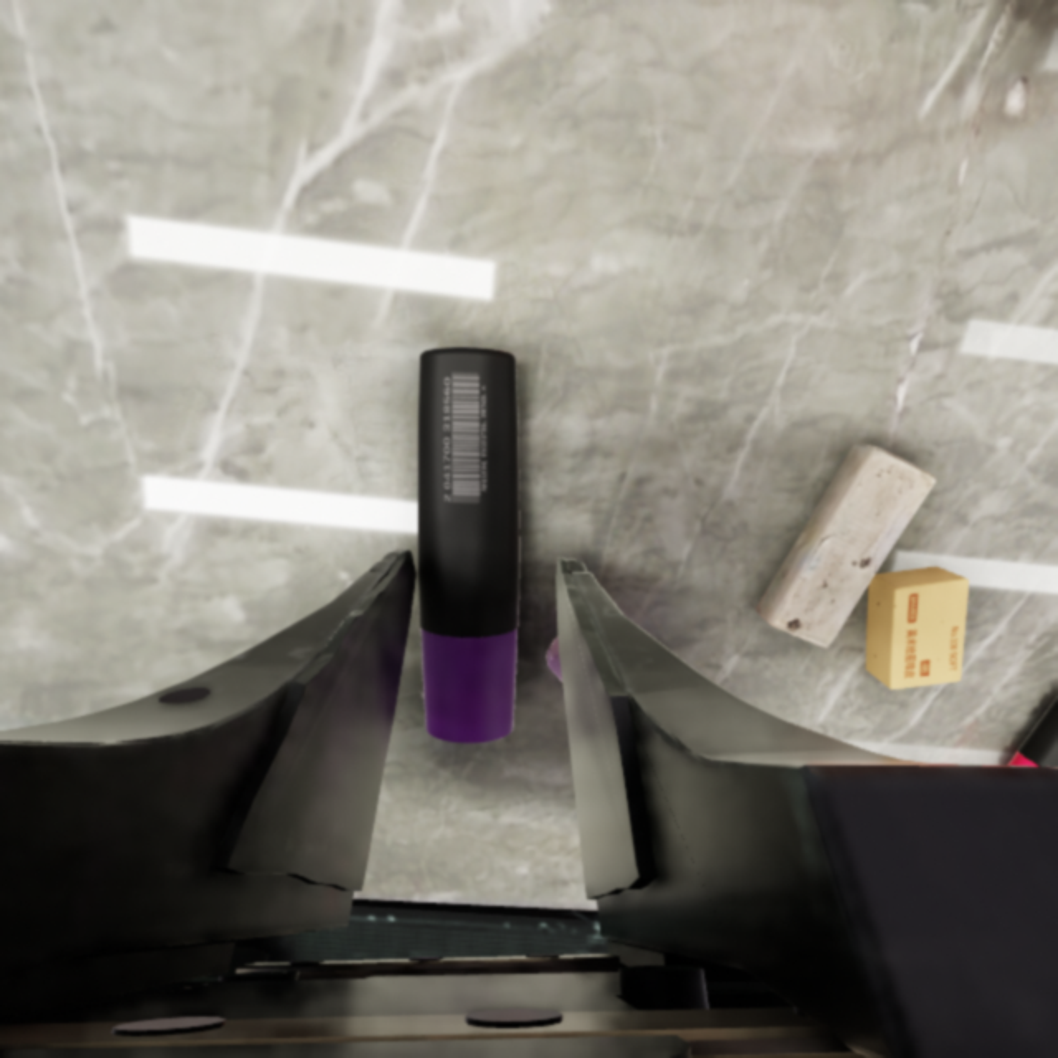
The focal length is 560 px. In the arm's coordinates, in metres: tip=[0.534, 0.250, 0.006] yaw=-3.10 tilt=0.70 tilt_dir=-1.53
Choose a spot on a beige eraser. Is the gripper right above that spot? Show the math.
Beige eraser: pixel (875, 500)
Going straight down, the gripper lands at: (481, 539)
Offset right in the image: about 0.105 m
Offset up in the image: about 0.011 m
Image right, in the arm's axes = (cos(yaw), sin(yaw)) = (cos(-3.10), sin(-3.10)) = (-0.999, -0.042)
Image up, in the arm's axes = (-sin(yaw), cos(yaw)) = (0.042, -0.999)
Move = offset right * image right + offset up * image up = 0.105 * (-0.999, -0.042) + 0.011 * (0.042, -0.999) = (-0.104, -0.015) m
New position = tip + move = (0.534, 0.250) + (-0.104, -0.015) = (0.430, 0.235) m
Length of the move = sqrt((-0.104)^2 + (-0.015)^2) = 0.105 m
Lined up (within 0.02 m)? 0.105 >= 0.02, so no
